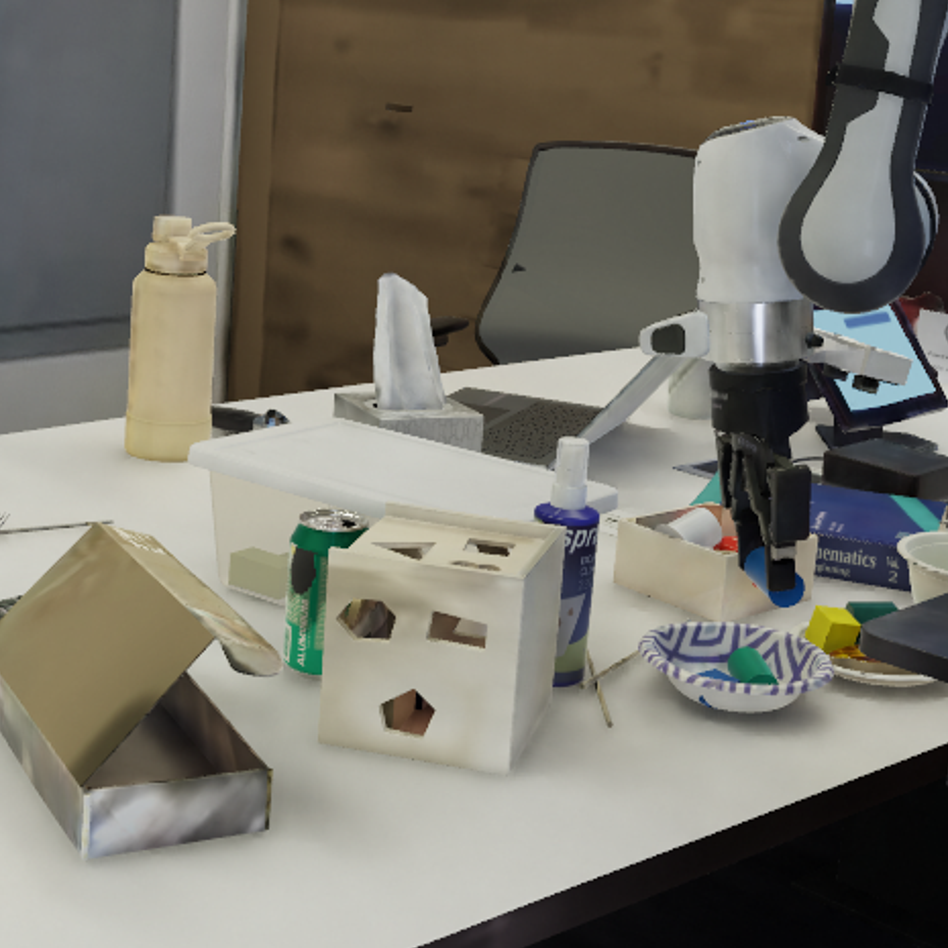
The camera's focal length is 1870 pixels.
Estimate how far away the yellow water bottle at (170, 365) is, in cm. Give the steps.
Actual size ~ 26.6 cm
Edge pixels: (159, 462), (189, 218)
Size in the image = sqrt((189 - 159)**2 + (462 - 218)**2) = 246 px
Distance = focal length * actual size / size in the image = 1870 * 26.6 / 246 = 202.2 cm
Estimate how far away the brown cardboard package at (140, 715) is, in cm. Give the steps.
Actual size ~ 16.5 cm
Edge pixels: (51, 813), (235, 611)
Size in the image = sqrt((235 - 51)**2 + (813 - 611)**2) = 273 px
Distance = focal length * actual size / size in the image = 1870 * 16.5 / 273 = 113.0 cm
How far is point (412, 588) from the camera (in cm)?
126.9
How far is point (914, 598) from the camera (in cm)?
170.3
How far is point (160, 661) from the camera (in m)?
1.14
